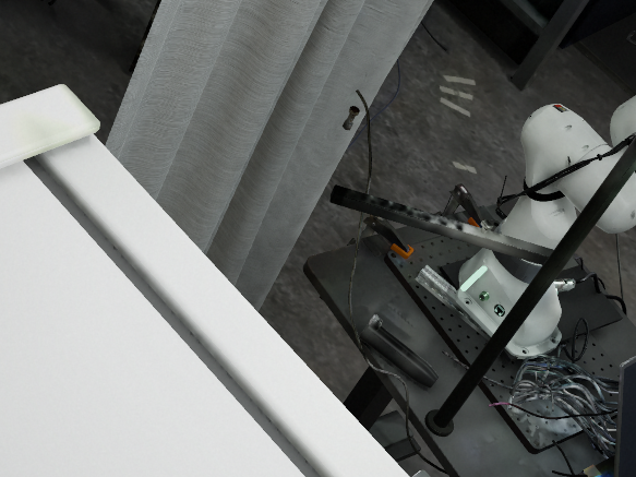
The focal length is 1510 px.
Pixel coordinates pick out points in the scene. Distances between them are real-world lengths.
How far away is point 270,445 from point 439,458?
134.7 centimetres

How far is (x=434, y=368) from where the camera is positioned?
8.683ft

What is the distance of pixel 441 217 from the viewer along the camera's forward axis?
90.20 inches

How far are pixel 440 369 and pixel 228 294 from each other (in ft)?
4.550

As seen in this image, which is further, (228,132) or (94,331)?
(228,132)

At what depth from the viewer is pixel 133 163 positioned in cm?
239.1

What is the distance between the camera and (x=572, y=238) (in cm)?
223.8

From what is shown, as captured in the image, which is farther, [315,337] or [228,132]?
[315,337]

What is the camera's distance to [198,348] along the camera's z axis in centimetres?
126.6

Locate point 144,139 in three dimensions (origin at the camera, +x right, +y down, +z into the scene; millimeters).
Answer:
(-271, -155, 2358)

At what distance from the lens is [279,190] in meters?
3.083

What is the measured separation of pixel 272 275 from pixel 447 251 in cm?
54.2

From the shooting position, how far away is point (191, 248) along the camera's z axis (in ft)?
4.345

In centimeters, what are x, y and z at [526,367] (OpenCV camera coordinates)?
(36.7, 22.7, 268.6)

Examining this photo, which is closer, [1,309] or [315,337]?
[1,309]

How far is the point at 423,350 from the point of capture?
2664 mm

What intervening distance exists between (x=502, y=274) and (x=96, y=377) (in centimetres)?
155.9

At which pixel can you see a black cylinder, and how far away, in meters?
[396,353], 2.586 meters
